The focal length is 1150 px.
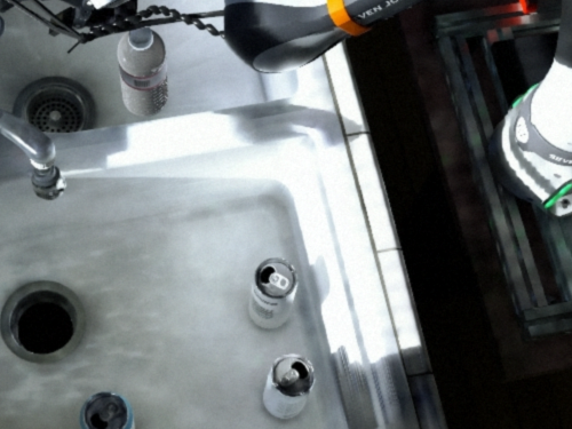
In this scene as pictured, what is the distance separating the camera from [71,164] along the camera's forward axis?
1.379 m

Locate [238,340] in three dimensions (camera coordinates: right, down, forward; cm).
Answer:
(-6.5, 17.2, 157.2)

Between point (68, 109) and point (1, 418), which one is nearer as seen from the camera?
point (1, 418)

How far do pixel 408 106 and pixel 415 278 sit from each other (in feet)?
2.111

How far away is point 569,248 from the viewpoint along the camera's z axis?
63.00 inches

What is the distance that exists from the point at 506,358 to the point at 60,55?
75.3 cm

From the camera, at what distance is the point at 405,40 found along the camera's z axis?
172.4 cm

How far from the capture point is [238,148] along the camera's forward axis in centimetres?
143.0

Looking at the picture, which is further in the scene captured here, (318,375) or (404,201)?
(404,201)

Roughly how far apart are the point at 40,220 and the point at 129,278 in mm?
151

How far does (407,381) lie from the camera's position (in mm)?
1337

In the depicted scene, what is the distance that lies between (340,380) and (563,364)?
31.2 cm

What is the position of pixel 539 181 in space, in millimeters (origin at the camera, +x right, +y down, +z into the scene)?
(338, -44, 1548)

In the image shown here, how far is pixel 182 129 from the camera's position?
1410 millimetres

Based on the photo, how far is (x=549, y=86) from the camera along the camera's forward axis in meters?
1.414

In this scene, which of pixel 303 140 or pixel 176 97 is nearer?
pixel 303 140

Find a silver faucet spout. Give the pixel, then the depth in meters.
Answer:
(38, 144), 1.173 meters

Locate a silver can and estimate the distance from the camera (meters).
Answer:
[287, 402], 1.420 meters

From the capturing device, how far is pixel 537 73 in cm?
166.5
